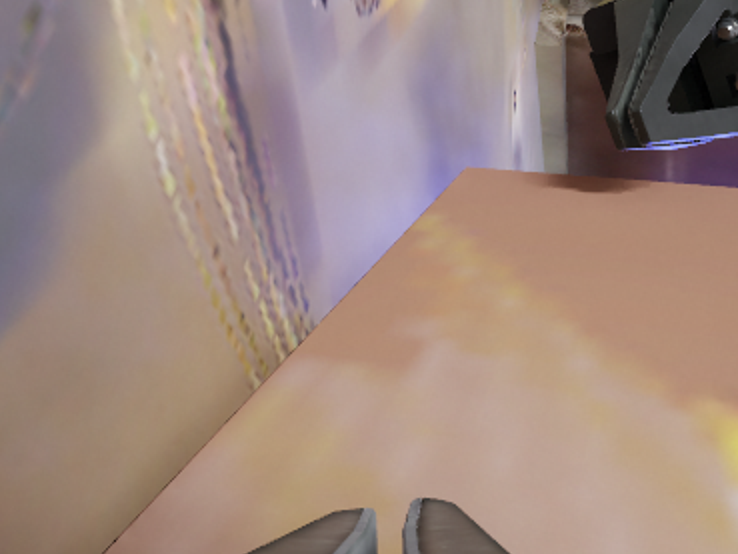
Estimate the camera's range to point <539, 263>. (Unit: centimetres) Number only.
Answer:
22.8
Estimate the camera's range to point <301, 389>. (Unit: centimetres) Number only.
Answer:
16.5
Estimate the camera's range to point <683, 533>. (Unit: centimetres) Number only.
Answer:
12.1
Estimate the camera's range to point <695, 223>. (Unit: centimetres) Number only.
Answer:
25.9
